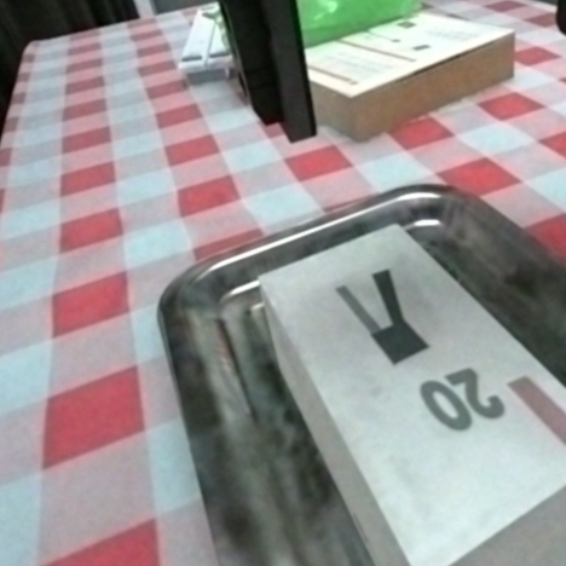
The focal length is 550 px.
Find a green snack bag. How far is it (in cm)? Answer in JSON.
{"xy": [329, 21], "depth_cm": 49.2}
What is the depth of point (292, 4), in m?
0.113
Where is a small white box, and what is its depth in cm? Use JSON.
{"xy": [385, 324], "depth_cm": 18.0}
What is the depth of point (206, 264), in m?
0.288
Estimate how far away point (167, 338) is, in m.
0.247
